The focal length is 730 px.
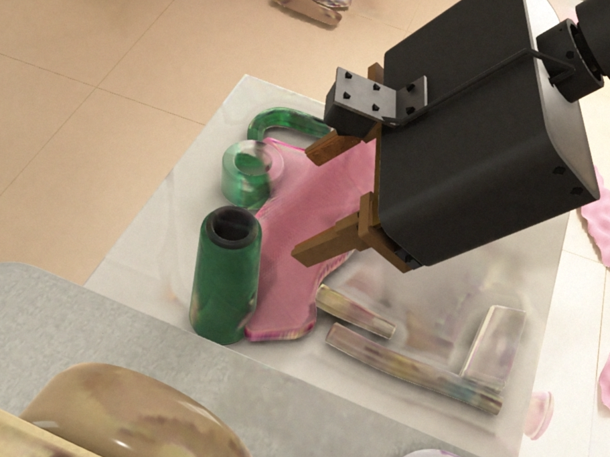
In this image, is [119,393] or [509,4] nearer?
[119,393]

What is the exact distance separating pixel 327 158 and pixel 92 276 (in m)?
0.206

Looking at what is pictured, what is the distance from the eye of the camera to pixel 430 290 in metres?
0.574

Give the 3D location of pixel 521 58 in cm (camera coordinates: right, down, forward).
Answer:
(9.7, -7.6, 32.9)

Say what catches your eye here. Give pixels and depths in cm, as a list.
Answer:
- green thread cone [214, 286]: 46.4 cm
- long thin brownish bar [370, 356]: 51.5 cm
- short hollow cylinder [236, 192]: 58.9 cm
- short narrow yellowish bar [329, 305]: 53.7 cm

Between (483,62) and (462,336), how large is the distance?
0.260m

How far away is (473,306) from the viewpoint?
0.570 metres

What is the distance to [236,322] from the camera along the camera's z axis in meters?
0.495

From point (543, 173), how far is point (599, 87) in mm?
65

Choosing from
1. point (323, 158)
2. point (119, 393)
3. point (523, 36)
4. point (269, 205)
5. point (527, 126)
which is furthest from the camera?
point (269, 205)

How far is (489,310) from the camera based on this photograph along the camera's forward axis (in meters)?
0.544

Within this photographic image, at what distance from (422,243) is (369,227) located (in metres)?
0.026

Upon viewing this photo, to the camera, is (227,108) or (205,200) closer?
(205,200)

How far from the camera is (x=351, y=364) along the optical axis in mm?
522

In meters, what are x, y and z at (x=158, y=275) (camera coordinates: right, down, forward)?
(-0.110, 0.035, 0.549)

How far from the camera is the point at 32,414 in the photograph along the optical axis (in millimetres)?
230

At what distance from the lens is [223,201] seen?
604mm

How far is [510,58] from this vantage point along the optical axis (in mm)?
326
